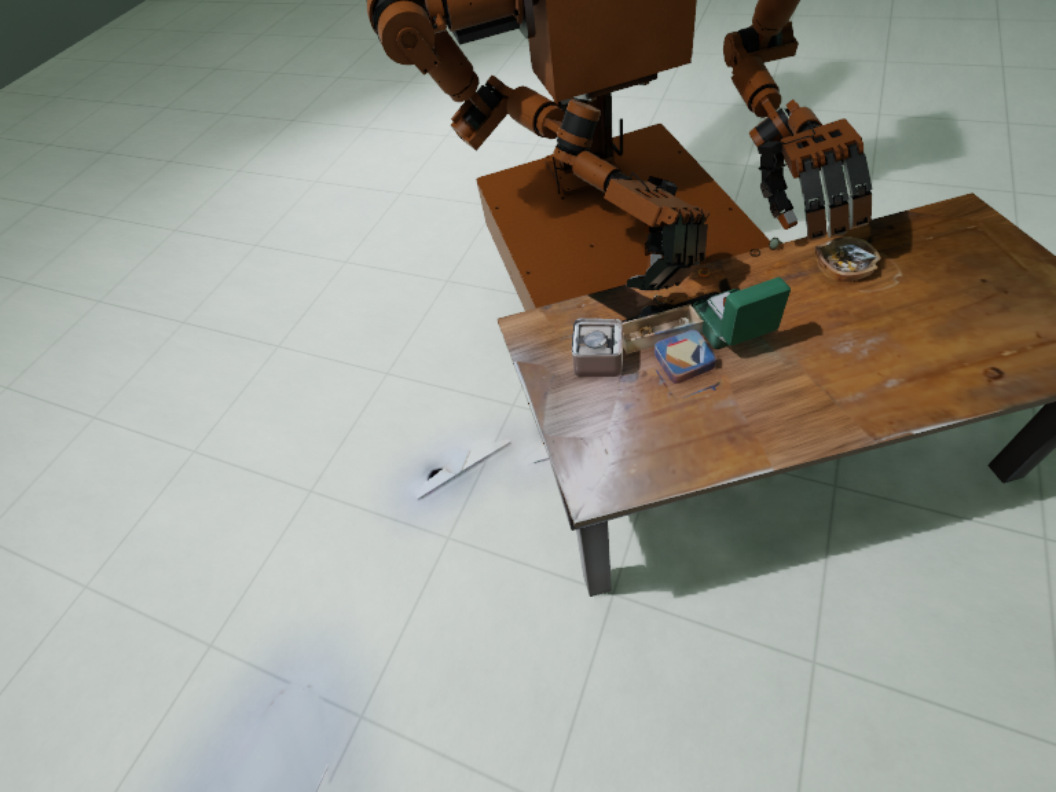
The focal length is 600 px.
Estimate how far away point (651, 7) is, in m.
1.125
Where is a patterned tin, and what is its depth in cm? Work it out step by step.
Pixel: (678, 362)
Opposite edges: (661, 365), (709, 345)
Span in the image = sqrt((709 - 661)^2 + (365 - 345)^2) = 52 px
Actual span: about 9.5 cm
Depth = focal length * actual span / span in the image = 600 * 9.5 / 52 = 109.6 cm
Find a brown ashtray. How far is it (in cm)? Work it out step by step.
Pixel: (824, 250)
Opposite edges: (821, 268), (874, 248)
Span in the image = sqrt((874 - 821)^2 + (268 - 248)^2) = 57 px
Actual span: about 10.9 cm
Depth = focal length * actual span / span in the image = 600 * 10.9 / 57 = 114.7 cm
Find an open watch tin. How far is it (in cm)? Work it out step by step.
Pixel: (615, 365)
Opposite edges: (597, 319), (597, 376)
Span in the image = 376 - 319 = 57 px
Actual span: about 10.8 cm
Depth = focal length * actual span / span in the image = 600 * 10.8 / 57 = 113.7 cm
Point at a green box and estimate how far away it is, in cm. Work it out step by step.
Pixel: (741, 310)
Opposite edges: (702, 327), (787, 299)
Span in the image = sqrt((787 - 702)^2 + (327 - 299)^2) = 89 px
Actual span: about 16.0 cm
Depth = focal length * actual span / span in the image = 600 * 16.0 / 89 = 107.9 cm
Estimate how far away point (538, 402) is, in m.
1.104
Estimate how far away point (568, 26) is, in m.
1.107
